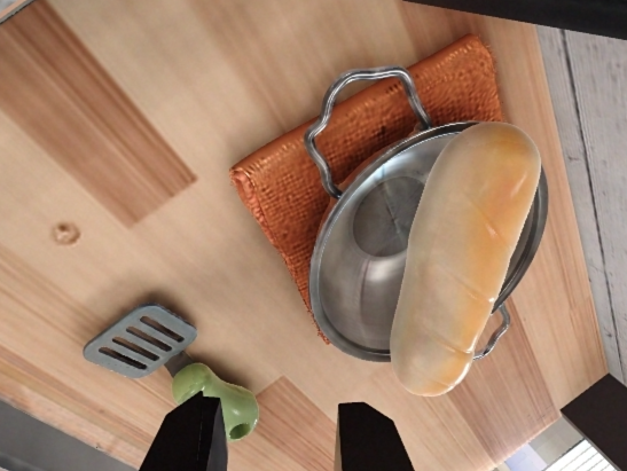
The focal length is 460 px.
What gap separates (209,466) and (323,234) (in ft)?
0.25

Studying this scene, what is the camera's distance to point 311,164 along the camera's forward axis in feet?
0.53

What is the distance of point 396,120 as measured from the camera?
0.17 m

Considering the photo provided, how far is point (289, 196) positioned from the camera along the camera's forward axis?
0.544 ft

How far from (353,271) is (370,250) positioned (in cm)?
1.1

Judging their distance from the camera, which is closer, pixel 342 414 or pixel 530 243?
pixel 342 414

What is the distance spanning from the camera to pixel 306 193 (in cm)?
16.8

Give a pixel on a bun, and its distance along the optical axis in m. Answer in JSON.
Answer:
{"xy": [478, 188], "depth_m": 0.131}

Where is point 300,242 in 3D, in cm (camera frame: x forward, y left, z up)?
(17.9, 0.5, -0.3)

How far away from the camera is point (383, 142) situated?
0.17 metres

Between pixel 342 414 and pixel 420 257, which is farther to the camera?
pixel 420 257

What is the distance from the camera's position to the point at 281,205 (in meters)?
0.17

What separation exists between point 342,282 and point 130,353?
0.09 m

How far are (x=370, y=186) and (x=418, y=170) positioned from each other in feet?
0.07

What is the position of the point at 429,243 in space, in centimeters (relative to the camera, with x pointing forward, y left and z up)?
(14.2, -3.5, -0.2)

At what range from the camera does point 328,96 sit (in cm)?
12.4

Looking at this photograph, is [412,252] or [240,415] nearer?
[412,252]

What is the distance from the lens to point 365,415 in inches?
3.73
